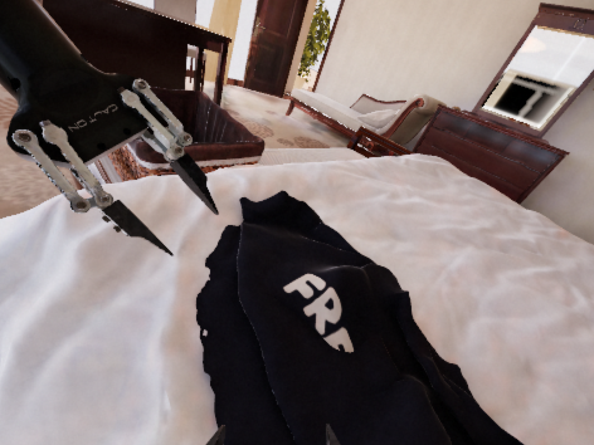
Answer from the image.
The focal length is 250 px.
Input: What's the forward offset of the spot at column 98, row 342 from the fingertips along the tool axis?
Options: 1.4 inches | 0.7 inches | 4.7 inches | 2.5 inches
Output: 4.7 inches
Input: How far off is the spot at column 47, row 150 from the hand's fingertips?
Options: 87.4 inches | 18.1 inches | 39.8 inches | 8.3 inches
Output: 8.3 inches
Input: what's the side-to-side gap from the fingers to the spot at column 98, row 342
Options: 7.3 inches right | 7.3 inches left
Output: 7.3 inches left
